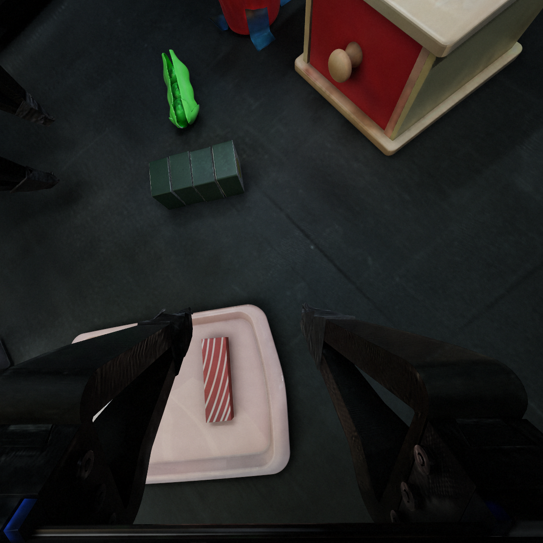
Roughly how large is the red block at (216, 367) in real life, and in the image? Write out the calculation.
Real span ≈ 7.5 cm
Endpoints: (214, 338), (220, 421)
Span in pixels = √((220 - 214)² + (421 - 338)²) = 83 px
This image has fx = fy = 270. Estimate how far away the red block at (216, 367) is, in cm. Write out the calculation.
Depth = focal length × real span / span in pixels = 270 × 7.5 / 83 = 24.4 cm
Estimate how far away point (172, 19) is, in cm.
34.2
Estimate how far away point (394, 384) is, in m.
0.063
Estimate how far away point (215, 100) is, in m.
0.312
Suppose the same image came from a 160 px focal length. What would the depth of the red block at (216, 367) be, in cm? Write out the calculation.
Depth = focal length × real span / span in pixels = 160 × 7.5 / 83 = 14.5 cm
